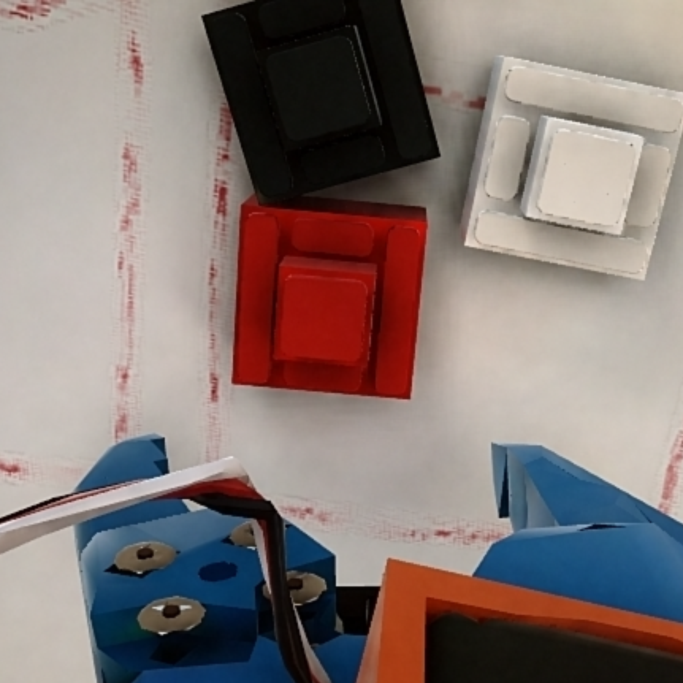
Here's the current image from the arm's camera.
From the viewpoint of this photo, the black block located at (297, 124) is 17.6 centimeters away.
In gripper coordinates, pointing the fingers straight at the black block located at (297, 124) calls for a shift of 1.5 centimeters left and 4.9 centimeters up.
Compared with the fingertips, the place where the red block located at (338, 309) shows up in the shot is higher.
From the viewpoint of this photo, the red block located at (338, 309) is 18.4 centimeters away.
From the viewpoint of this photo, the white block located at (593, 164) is 17.8 centimeters away.
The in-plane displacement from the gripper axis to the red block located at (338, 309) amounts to 0.9 centimeters left and 2.0 centimeters up.
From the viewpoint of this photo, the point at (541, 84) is 18.4 centimeters away.
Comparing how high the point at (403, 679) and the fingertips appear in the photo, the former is lower.
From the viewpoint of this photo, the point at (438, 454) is 22.4 centimeters away.
